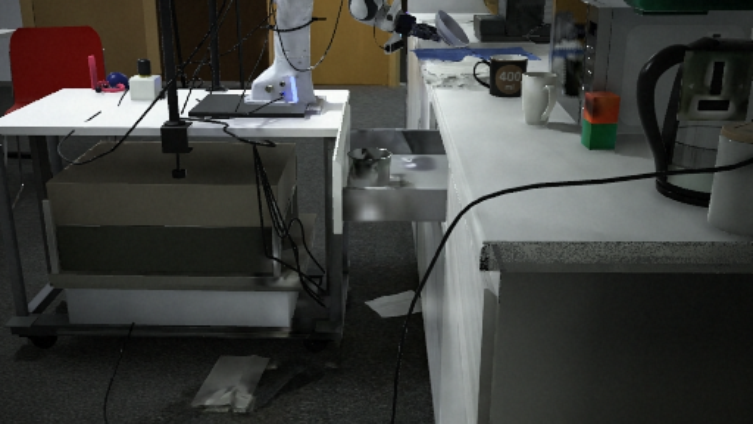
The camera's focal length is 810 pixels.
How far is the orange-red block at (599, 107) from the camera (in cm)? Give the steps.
Actual span: about 6.3 cm
Endpoints: (584, 107), (619, 107)
Span in the image = 619 - 584 = 35 px
Distance from the camera = focal length * actual span / span in the image = 810 * 6.3 / 35 = 145.8 cm
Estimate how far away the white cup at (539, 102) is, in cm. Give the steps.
Actual span: about 11.7 cm
Endpoints: (539, 72), (539, 125)
Span in the image = 125 - 72 = 53 px
Distance from the camera = focal length * actual span / span in the image = 810 * 11.7 / 53 = 178.8 cm
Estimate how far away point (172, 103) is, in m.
2.25
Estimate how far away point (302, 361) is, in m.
2.54
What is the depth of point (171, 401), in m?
2.32
